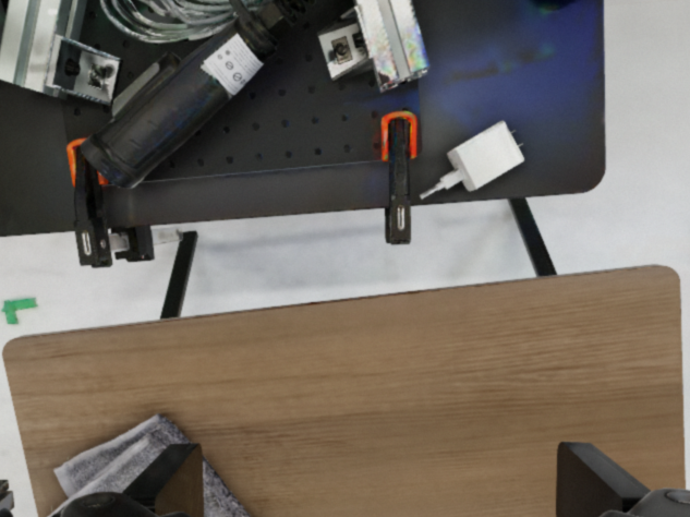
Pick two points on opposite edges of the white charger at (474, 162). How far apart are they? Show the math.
Physical span ~ 8.9 cm
Opposite edges: (419, 195), (514, 140)
Span in the image = sqrt((514 - 419)**2 + (195 - 140)**2) = 110 px
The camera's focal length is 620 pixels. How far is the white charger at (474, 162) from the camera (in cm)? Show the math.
Depth = focal length * physical span / span in the image = 620 * 8.9 / 110 = 50.2 cm
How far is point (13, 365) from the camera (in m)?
0.586
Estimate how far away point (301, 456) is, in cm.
59.3
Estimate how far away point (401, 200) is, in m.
0.499
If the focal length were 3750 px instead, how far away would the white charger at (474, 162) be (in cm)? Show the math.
Depth = focal length * physical span / span in the image = 3750 * 8.9 / 110 = 303.4 cm
